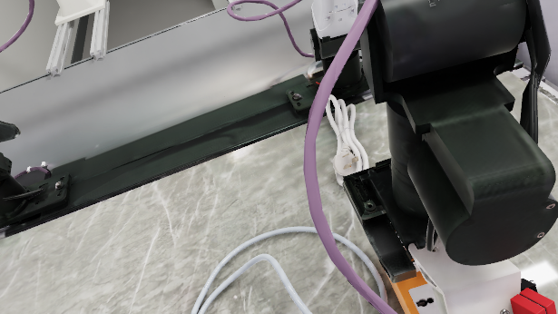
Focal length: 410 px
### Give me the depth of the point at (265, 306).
about 0.496 meters

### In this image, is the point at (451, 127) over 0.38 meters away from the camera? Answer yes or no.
no

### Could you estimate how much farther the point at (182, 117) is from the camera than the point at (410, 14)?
about 0.584 meters

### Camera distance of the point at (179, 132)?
about 0.757 meters

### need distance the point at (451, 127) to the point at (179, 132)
about 0.608 meters

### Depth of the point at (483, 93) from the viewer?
about 0.226 meters

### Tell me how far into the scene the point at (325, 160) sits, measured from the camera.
about 0.635 meters

